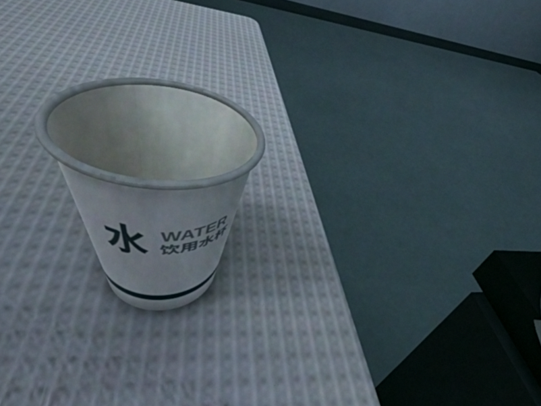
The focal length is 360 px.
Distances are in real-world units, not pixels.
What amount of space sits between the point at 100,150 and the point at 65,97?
28 mm

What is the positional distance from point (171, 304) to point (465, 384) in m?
0.196

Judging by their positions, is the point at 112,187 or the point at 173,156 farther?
the point at 173,156

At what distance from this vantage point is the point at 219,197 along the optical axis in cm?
13.0

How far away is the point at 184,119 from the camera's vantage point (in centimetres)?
17.0

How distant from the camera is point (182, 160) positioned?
7.22 inches

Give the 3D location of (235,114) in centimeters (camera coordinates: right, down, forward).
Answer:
(-1.5, -3.8, 15.8)

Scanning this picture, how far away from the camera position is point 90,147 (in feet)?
0.513

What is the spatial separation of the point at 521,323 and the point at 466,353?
0.145 feet

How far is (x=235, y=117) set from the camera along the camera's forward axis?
159 mm

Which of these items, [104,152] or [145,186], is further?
[104,152]

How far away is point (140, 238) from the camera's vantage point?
0.439ft

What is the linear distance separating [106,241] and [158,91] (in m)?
0.067

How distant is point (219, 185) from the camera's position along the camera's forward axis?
0.411 ft

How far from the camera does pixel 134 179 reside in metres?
0.112

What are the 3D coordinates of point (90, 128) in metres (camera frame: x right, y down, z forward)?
(-0.071, -0.029, 0.153)

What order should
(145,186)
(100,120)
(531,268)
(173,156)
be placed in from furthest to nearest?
(531,268)
(173,156)
(100,120)
(145,186)
